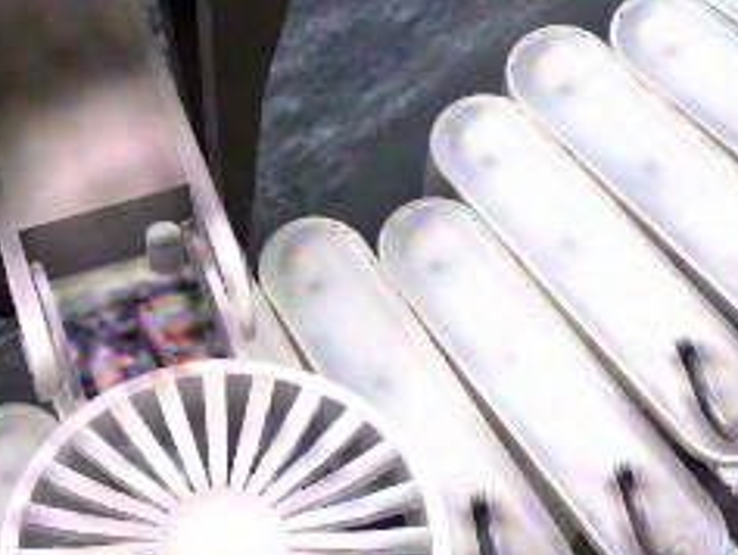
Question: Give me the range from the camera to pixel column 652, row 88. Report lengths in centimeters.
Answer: 44.7 cm.

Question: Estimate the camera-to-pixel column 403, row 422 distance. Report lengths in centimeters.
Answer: 41.4 cm.

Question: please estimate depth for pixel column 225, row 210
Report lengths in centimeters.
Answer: 32.6 cm.

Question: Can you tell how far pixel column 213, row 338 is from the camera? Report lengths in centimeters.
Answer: 32.9 cm.

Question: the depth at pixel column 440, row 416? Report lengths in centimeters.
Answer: 41.5 cm.

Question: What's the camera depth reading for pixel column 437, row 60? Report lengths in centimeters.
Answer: 48.9 cm.

